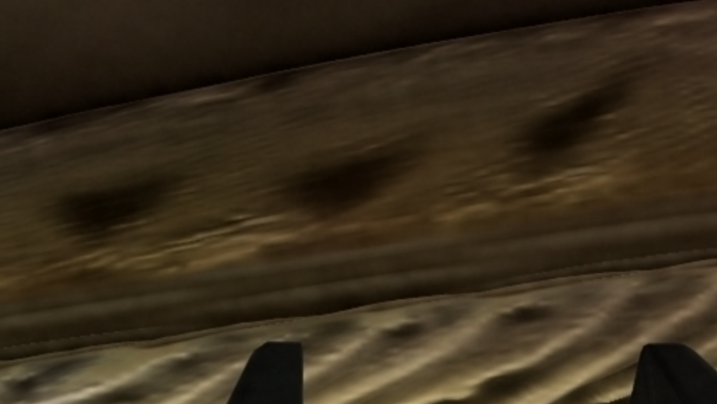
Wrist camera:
The spot at pixel [559, 266] appears at a camera distance of 0.134m.
The real-world distance between the spot at pixel [417, 221] and the spot at pixel [559, 266] is approximately 0.019m.
From the look of it, the spot at pixel [588, 339] is 0.120m from the camera.
